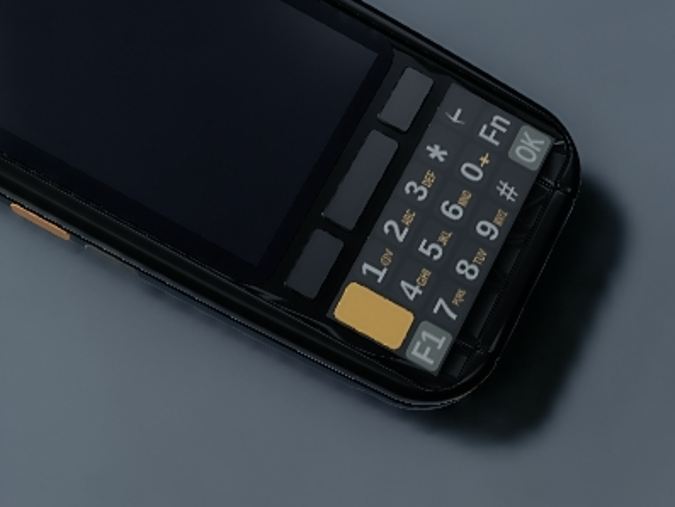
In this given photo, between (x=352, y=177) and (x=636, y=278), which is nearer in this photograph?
(x=352, y=177)

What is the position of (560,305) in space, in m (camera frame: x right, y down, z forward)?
(0.048, 0.011, 0.281)

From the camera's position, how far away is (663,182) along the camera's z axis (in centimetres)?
29.3

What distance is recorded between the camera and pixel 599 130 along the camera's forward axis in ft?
0.968

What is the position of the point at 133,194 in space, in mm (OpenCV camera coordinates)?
(-39, -11, 250)

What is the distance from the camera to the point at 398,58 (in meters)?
0.268

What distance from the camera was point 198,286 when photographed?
0.247 meters

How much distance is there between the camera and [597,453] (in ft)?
0.891

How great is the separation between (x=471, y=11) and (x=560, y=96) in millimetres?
28

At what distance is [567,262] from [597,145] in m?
0.029

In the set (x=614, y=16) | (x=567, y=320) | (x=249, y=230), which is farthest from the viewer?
(x=614, y=16)

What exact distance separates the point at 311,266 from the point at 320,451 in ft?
0.131

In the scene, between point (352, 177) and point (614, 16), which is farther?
point (614, 16)

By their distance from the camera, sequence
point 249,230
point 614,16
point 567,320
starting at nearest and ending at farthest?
point 249,230
point 567,320
point 614,16

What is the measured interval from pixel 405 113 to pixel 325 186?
2.3 centimetres

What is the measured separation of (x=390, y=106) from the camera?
0.864 feet

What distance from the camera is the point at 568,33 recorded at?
0.302m

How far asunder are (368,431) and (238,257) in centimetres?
4.7

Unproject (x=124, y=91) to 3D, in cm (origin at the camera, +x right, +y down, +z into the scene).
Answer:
(-4.1, -3.2, 25.6)

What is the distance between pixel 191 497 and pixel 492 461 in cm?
6.2

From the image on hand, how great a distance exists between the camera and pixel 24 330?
265mm

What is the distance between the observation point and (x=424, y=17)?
0.298 meters

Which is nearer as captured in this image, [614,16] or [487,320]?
[487,320]
